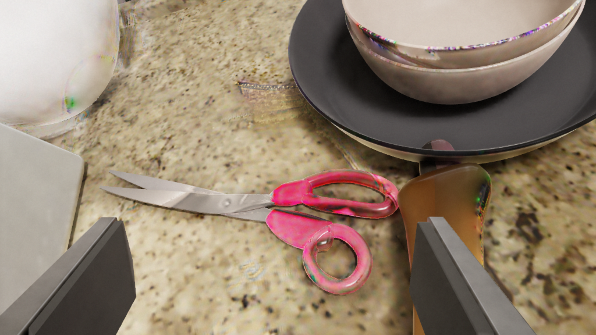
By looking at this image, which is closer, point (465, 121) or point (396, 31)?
point (465, 121)

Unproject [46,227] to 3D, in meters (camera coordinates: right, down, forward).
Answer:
(-0.180, 0.043, 0.305)

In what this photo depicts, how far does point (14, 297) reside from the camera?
0.268 meters

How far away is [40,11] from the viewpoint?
298 mm

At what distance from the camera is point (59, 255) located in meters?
0.301

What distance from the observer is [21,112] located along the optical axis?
348 millimetres

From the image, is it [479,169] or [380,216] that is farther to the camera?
[380,216]

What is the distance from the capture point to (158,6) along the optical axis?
0.474m

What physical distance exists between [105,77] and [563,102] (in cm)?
37.0

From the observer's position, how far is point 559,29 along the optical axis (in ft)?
0.779

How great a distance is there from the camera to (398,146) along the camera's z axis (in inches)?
9.66

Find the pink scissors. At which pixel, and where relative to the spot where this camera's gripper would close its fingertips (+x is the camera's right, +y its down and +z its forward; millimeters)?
(298, 230), offset (7, 15, 155)

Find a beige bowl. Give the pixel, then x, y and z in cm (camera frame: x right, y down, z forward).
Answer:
(505, 75), at (12.0, -5.3, 24.7)

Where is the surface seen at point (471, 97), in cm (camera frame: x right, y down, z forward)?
(11.0, -4.4, 27.1)

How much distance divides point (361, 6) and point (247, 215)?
0.571 ft

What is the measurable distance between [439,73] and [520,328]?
19.7 centimetres

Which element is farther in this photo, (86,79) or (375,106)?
(86,79)

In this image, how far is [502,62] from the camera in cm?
23.8

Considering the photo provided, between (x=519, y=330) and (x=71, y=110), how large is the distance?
0.398 metres
